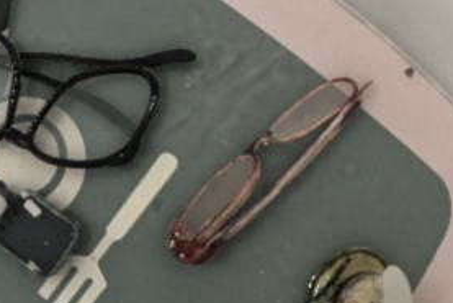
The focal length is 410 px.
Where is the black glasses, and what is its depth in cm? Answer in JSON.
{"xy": [80, 115], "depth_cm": 22.4}
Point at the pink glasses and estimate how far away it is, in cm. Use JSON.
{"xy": [242, 174], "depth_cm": 21.6}
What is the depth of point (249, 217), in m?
0.211
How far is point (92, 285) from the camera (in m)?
0.215
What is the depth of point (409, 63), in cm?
25.8
